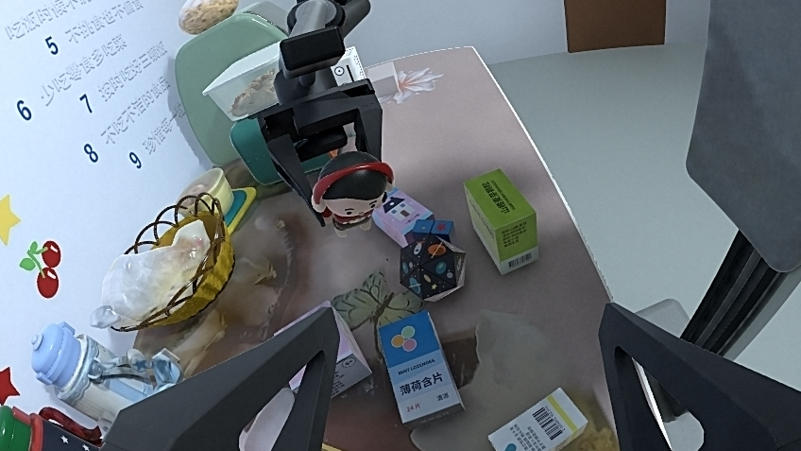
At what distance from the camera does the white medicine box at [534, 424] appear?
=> It's roughly 25.0 cm from the lens.
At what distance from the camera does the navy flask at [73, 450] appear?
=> It's roughly 22.4 cm from the lens.
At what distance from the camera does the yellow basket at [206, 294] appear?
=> It's roughly 42.1 cm from the lens.
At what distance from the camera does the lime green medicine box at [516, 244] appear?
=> It's roughly 35.9 cm from the lens.
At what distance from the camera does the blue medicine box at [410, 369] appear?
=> It's roughly 31.3 cm from the lens.
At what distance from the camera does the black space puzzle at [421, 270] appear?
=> It's roughly 34.0 cm from the lens.
